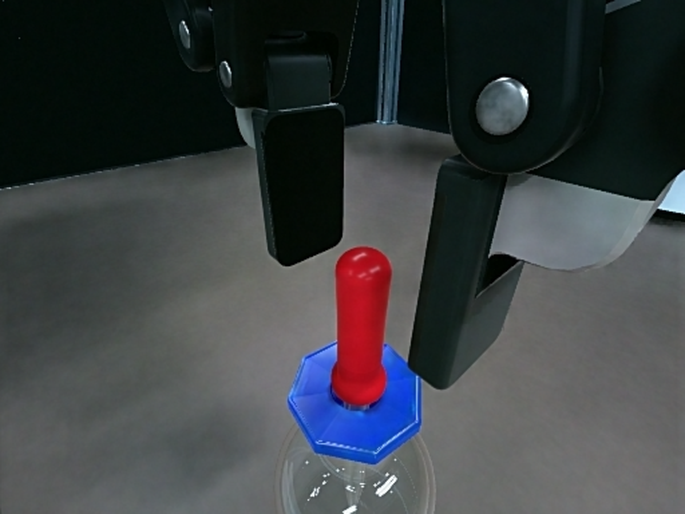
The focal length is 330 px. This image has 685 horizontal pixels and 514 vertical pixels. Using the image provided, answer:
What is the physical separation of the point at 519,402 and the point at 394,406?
0.16 metres

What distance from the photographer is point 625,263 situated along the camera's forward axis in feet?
1.10

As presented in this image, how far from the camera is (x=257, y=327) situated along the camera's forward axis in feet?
0.84

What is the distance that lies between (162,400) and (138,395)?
0.056ft

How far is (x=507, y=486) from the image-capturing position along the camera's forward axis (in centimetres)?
16.4

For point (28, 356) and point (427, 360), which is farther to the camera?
point (28, 356)

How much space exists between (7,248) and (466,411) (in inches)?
18.72

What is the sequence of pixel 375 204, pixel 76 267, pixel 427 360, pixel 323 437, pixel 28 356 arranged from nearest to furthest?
pixel 427 360 → pixel 323 437 → pixel 28 356 → pixel 76 267 → pixel 375 204

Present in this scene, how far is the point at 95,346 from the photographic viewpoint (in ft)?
0.79

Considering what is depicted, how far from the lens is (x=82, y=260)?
0.34 metres

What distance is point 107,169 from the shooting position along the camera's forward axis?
597mm

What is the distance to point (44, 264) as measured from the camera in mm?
329

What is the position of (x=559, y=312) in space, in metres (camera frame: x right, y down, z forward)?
(0.180, 0.046, 0.272)

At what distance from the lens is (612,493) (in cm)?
16.2

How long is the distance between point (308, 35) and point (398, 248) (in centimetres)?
29.3

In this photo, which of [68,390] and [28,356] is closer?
[68,390]

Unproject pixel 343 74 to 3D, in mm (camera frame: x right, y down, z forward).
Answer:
(0, -42, 75)
